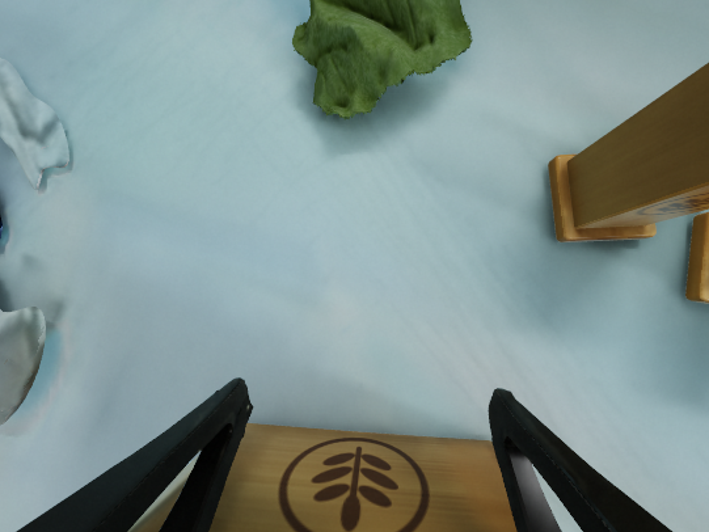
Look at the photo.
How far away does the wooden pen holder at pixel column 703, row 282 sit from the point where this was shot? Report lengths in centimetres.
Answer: Relative to the camera, the wooden pen holder at pixel column 703, row 282 sits at a depth of 13.4 cm.
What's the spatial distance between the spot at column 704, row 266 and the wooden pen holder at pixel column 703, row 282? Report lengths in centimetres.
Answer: The Euclidean distance from the spot at column 704, row 266 to the wooden pen holder at pixel column 703, row 282 measures 0.9 cm.
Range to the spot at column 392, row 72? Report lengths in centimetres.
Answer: The spot at column 392, row 72 is at a depth of 14.1 cm.
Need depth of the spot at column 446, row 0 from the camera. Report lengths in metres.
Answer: The distance between the lens and the spot at column 446, row 0 is 0.143 m.
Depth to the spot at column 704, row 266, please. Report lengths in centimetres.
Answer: The spot at column 704, row 266 appears at a camera distance of 13.5 cm.
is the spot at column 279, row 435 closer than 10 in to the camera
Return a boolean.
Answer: true
